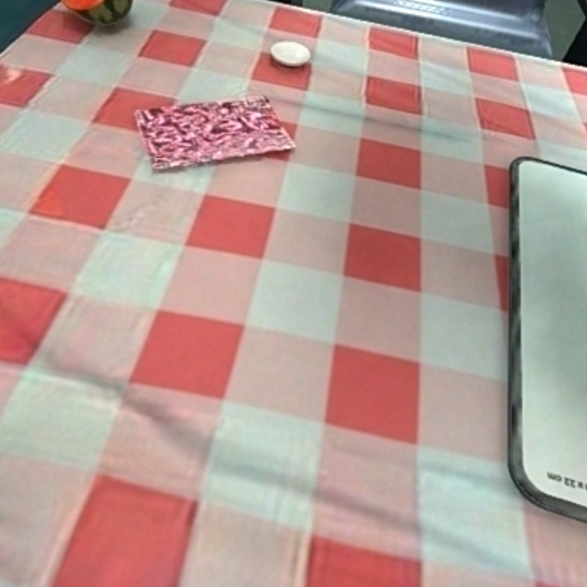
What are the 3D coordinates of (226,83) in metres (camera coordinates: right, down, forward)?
(-0.046, -0.146, 0.360)

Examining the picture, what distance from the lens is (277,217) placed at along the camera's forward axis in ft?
0.948

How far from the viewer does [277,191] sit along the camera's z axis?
30.1 centimetres

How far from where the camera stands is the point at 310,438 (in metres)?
0.217

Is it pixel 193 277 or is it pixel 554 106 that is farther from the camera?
pixel 554 106

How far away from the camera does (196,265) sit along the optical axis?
26.2cm

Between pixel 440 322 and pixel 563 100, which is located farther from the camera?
pixel 563 100

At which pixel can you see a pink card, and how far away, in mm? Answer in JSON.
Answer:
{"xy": [258, 121], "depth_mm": 337}

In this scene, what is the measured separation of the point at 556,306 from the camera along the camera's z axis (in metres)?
0.272

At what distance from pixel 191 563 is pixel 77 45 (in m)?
0.342

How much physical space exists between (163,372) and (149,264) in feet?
0.198

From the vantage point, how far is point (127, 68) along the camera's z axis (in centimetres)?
35.5

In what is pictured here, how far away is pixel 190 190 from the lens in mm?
293

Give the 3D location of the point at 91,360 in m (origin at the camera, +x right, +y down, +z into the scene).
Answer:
(-0.086, 0.028, 0.224)

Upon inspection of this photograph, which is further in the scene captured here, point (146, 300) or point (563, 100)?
point (563, 100)

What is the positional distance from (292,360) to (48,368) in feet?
0.336

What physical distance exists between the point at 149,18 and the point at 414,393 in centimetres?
34.6

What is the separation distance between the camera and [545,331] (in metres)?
0.261
